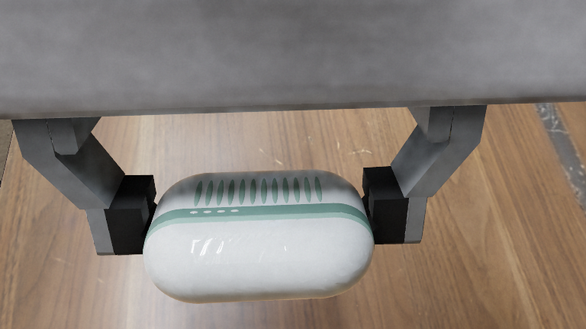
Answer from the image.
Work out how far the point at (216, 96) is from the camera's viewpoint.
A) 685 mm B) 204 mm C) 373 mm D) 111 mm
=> D
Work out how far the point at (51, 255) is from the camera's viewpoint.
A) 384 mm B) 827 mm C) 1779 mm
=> A
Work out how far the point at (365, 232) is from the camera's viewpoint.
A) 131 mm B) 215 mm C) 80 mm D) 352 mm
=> A
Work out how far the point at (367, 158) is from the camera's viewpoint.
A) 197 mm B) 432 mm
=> B
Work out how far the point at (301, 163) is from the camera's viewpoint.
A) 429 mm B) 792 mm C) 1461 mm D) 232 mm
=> A
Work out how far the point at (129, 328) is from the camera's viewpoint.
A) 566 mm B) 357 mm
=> B
